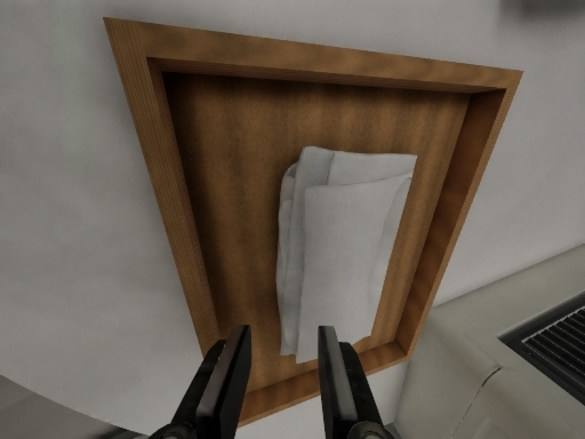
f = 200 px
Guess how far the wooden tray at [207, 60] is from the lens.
64 mm.
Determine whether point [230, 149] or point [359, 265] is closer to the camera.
Point [230, 149].
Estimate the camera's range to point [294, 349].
152 mm.
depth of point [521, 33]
123 mm.
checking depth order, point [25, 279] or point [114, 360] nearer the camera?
Point [25, 279].
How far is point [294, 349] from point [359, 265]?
83 mm.
